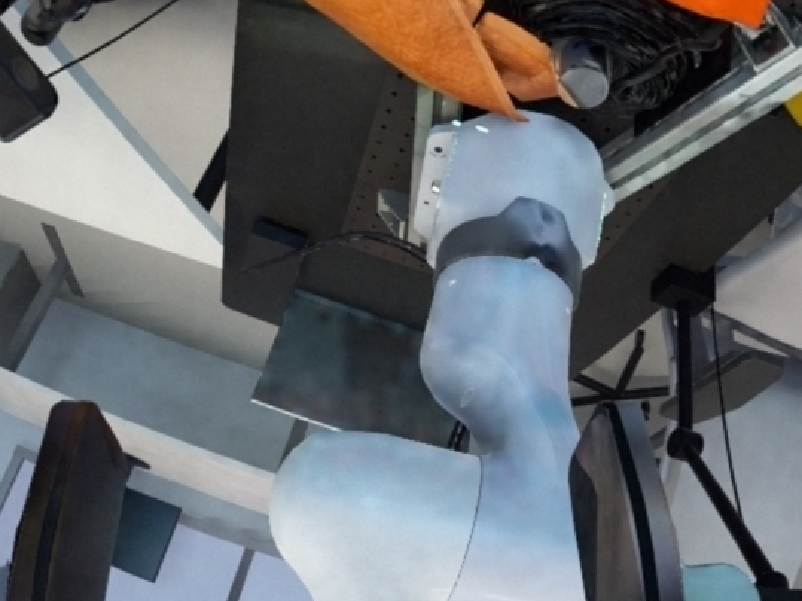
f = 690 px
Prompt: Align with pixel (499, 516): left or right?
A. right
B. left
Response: A

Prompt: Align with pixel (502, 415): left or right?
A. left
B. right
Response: B

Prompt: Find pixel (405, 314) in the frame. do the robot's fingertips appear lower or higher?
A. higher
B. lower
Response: B

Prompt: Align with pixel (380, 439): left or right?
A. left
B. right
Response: B

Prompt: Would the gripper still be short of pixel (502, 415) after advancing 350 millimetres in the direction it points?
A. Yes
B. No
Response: B

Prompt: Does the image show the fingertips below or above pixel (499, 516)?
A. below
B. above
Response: B

